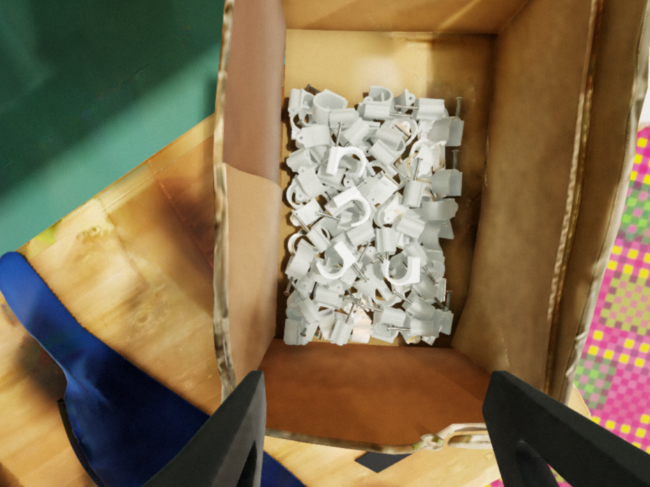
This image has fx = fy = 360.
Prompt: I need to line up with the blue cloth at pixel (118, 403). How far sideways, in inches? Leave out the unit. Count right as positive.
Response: -6.4

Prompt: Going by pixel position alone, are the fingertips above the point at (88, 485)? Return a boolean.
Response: true

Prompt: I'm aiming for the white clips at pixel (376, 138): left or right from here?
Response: right

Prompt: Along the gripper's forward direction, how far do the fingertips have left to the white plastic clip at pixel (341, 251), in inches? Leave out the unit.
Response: 5.3

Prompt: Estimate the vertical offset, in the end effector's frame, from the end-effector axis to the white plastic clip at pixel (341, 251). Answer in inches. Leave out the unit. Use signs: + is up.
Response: -1.1

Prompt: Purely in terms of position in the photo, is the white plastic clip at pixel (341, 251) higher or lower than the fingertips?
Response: higher

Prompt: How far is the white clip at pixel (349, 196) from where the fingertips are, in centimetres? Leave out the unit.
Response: 14.7

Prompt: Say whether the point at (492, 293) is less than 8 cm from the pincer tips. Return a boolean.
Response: false

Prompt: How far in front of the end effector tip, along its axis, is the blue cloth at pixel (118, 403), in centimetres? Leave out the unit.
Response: 12.7

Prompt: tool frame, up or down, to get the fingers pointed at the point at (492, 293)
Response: down

